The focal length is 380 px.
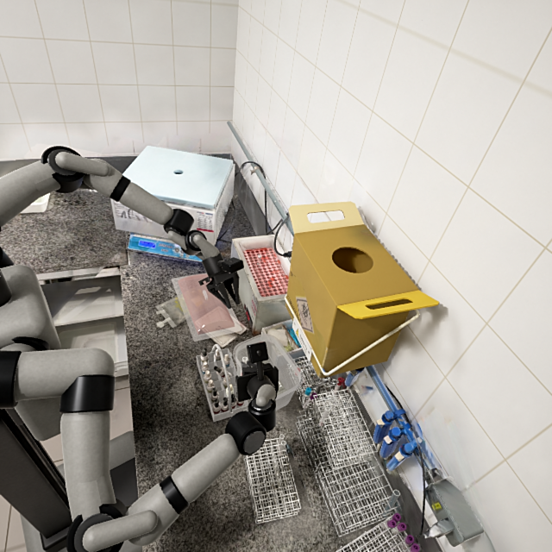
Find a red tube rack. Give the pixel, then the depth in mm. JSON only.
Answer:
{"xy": [247, 252], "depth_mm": 1435}

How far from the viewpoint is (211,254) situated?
99.6 cm

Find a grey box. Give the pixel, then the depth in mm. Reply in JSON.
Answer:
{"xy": [459, 515], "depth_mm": 689}

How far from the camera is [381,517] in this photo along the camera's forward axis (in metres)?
0.921

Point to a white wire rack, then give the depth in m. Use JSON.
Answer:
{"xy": [254, 498], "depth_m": 0.947}

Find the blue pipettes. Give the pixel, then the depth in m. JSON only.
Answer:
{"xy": [386, 444], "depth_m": 0.815}

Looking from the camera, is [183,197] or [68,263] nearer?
[183,197]

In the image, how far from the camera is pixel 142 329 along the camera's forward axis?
1.282 meters

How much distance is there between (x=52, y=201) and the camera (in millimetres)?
1716

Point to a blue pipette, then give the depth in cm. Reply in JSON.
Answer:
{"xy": [386, 419], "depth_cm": 82.4}

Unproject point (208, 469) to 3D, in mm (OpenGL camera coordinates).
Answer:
(-121, -346, -683)

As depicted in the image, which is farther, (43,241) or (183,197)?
(43,241)

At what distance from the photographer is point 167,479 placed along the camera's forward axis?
67.7 cm

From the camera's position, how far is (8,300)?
2.307 feet

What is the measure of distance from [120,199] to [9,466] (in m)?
0.717

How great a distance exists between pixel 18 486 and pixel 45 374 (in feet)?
2.051

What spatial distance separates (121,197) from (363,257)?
586mm

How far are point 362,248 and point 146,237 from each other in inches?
37.96

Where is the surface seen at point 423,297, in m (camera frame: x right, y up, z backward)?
(0.263, -0.039, -0.681)

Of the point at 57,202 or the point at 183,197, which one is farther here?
the point at 57,202

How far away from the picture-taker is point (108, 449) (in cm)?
66.9

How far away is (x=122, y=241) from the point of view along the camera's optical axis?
5.187 feet
